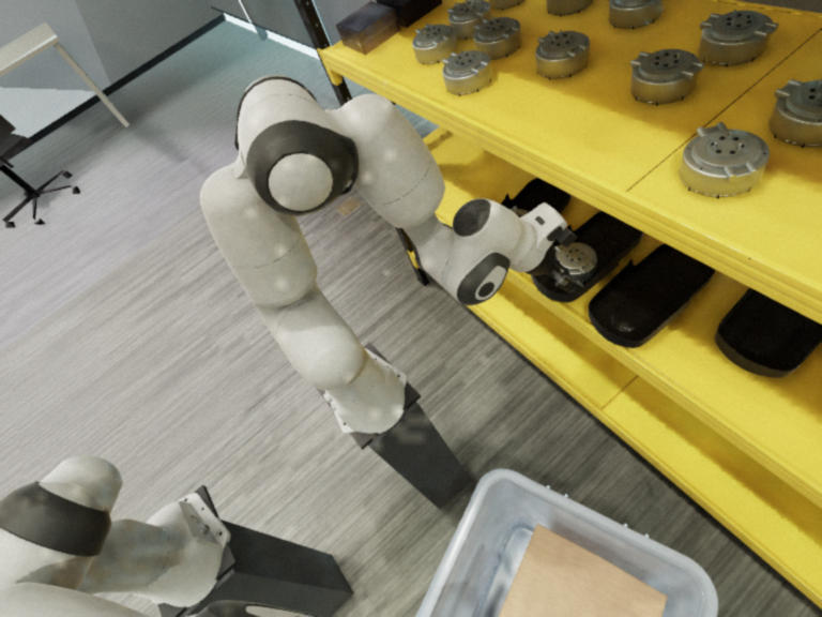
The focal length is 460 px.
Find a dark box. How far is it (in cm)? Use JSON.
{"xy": [368, 31], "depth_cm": 109.4}
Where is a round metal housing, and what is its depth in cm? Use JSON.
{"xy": [736, 151], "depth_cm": 57.5}
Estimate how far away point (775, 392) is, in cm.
82.3
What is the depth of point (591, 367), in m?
1.37
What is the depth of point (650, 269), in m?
1.02
